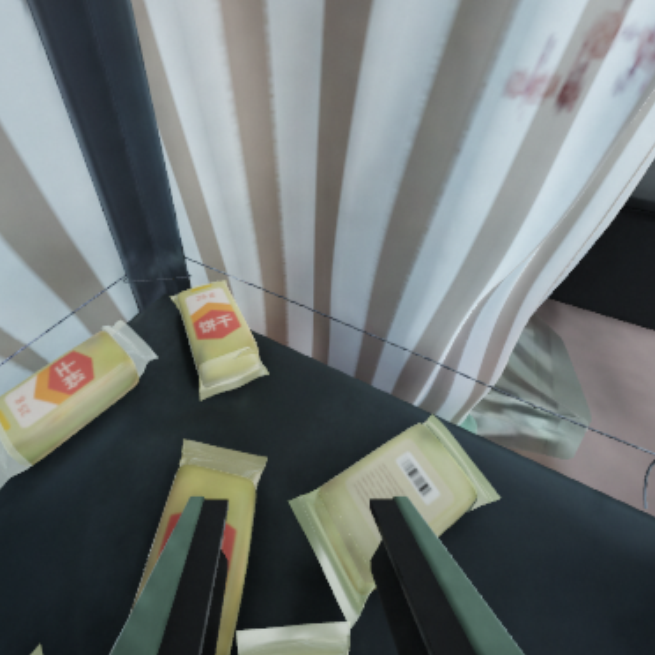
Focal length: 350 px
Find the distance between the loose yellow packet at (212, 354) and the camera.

Looks like 20 centimetres.

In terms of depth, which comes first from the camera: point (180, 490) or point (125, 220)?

Point (180, 490) is the nearer one.

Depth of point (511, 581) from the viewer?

Roughly 19 centimetres from the viewpoint.

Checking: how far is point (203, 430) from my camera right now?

Somewhere near 20 centimetres.

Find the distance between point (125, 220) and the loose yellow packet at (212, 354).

Somewhere around 10 centimetres.

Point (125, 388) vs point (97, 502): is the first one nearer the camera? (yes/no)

No

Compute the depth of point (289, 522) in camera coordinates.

I'd say 18 centimetres.

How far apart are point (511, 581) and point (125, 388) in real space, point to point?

Straight line: 20 centimetres.

